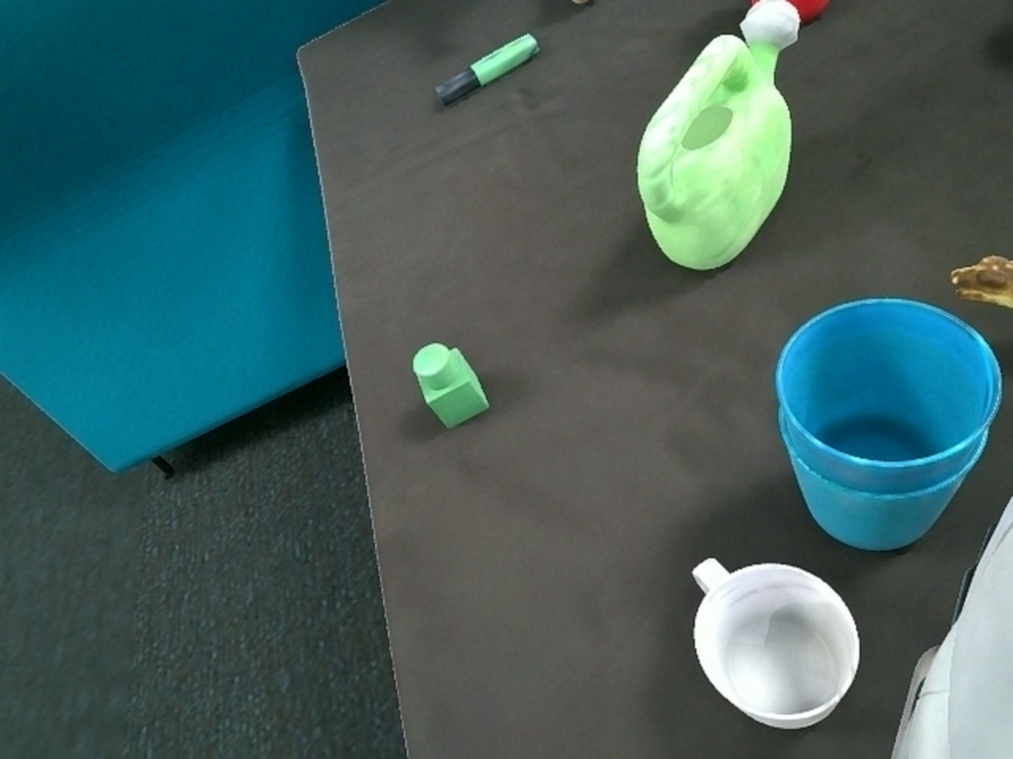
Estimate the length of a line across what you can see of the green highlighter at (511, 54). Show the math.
Actual span ≈ 6.4 cm
Opposite edges: (477, 75), (534, 41)
Span in pixels = √((534 − 477)² + (75 − 41)²) = 66 px
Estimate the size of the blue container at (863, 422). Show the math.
Actual span ≈ 7.9 cm
Opposite edges: (888, 299), (888, 492)
Span in pixels = 492 − 299 = 193 px
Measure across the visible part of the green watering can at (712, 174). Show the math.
Actual span ≈ 13.6 cm
Opposite edges: (706, 268), (722, 35)
Span in pixels = √((722 − 706)² + (268 − 35)²) = 234 px
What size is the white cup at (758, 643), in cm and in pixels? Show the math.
Actual span ≈ 6.3 cm
Opposite edges: (695, 643), (859, 643)
Span in pixels = 859 − 695 = 164 px
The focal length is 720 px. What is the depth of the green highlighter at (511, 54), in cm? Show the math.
Distance = focal length × actual span / span in pixels = 720 × 6.4 / 66 = 69.8 cm
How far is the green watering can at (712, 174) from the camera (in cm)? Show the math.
Distance = focal length × actual span / span in pixels = 720 × 13.6 / 234 = 41.8 cm
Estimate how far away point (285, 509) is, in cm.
123.1
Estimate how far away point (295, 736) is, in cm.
100.1
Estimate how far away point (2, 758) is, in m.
1.153
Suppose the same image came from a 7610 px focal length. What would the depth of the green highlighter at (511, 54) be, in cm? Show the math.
Distance = focal length × actual span / span in pixels = 7610 × 6.4 / 66 = 737.9 cm
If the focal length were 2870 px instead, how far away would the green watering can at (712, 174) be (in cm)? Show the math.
Distance = focal length × actual span / span in pixels = 2870 × 13.6 / 234 = 166.8 cm
